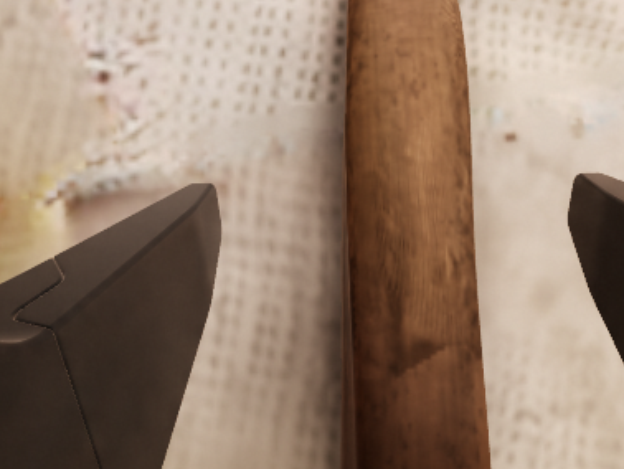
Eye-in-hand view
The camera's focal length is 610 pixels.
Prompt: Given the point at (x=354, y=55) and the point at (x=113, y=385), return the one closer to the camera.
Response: the point at (x=113, y=385)

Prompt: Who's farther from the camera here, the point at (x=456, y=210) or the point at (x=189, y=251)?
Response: the point at (x=456, y=210)

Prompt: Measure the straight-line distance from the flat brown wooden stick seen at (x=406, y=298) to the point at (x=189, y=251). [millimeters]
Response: roughly 71 millimetres

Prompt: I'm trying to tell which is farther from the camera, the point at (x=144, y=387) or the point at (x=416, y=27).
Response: the point at (x=416, y=27)

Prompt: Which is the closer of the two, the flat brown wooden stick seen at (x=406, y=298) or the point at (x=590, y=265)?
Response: the point at (x=590, y=265)

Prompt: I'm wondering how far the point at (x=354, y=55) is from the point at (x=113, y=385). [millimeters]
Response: roughly 115 millimetres

